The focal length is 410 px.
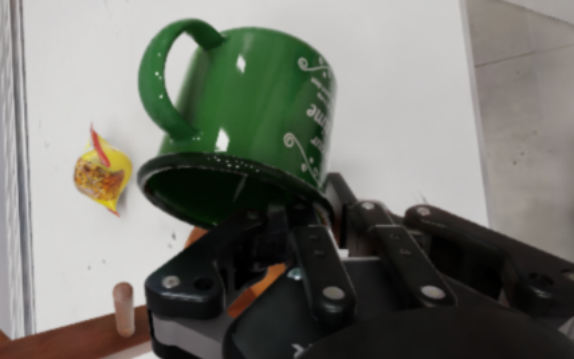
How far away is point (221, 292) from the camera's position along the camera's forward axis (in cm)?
11.5

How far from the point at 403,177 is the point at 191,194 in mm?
145

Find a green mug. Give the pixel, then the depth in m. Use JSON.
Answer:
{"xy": [270, 142], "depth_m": 0.159}

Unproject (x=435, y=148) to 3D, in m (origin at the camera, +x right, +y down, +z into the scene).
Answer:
(0.090, -0.020, 0.275)

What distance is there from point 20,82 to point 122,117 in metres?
0.427

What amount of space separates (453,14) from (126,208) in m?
0.360

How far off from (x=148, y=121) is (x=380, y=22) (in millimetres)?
254

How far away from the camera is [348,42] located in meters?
0.306

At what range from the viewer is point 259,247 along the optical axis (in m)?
0.155

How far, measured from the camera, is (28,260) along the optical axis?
688 millimetres

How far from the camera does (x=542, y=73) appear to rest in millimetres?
731

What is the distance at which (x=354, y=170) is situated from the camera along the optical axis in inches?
11.91

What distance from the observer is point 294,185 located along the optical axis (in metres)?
0.153

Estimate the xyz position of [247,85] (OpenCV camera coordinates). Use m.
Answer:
(-0.018, -0.039, 0.167)

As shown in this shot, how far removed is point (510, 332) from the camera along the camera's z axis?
0.072 m
